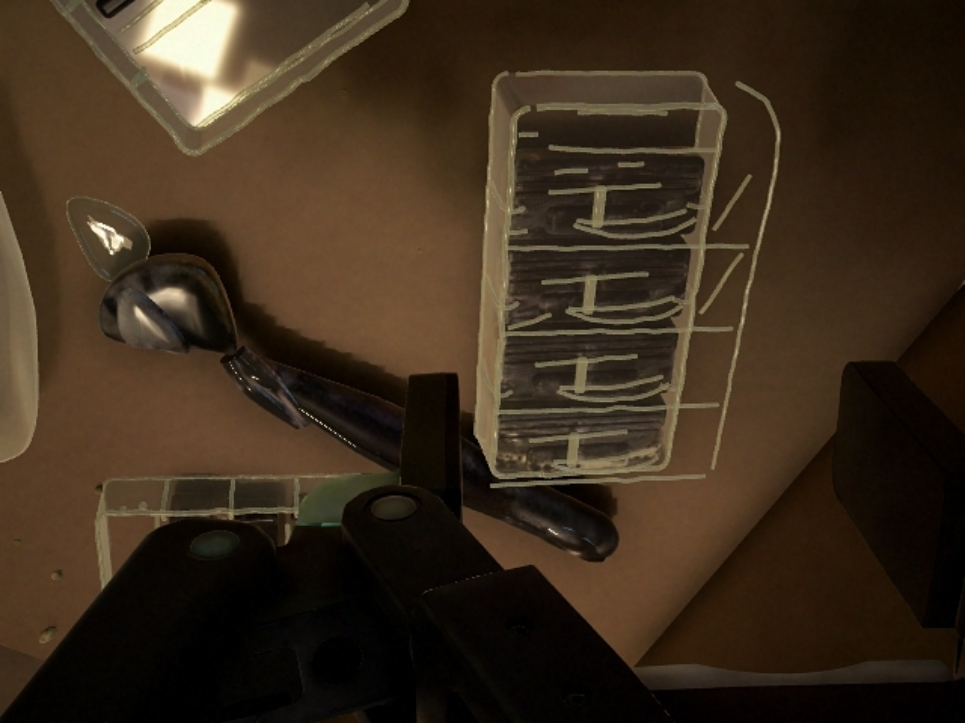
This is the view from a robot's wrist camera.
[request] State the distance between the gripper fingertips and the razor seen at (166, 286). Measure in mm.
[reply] About 89 mm.
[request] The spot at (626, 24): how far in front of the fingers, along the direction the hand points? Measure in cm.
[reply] It's 5.6 cm.
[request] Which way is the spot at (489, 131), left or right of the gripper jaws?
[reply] Left, as far as I can tell.
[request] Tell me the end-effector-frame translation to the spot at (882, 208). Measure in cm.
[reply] In the end effector's own frame, reaching the spot at (882, 208) takes a move of 6.0 cm to the right, 1.5 cm up and 6.7 cm forward.
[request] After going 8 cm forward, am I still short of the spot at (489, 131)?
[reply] No.
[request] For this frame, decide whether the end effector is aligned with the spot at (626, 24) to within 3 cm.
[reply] No.
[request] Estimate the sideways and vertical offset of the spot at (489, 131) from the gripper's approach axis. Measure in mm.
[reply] Move the gripper 21 mm to the left and 33 mm up.
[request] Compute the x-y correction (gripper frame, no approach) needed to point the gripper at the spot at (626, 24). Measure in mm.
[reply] The sideways and vertical offset from the gripper's axis to the spot at (626, 24) is 3 mm to the right and 52 mm up.
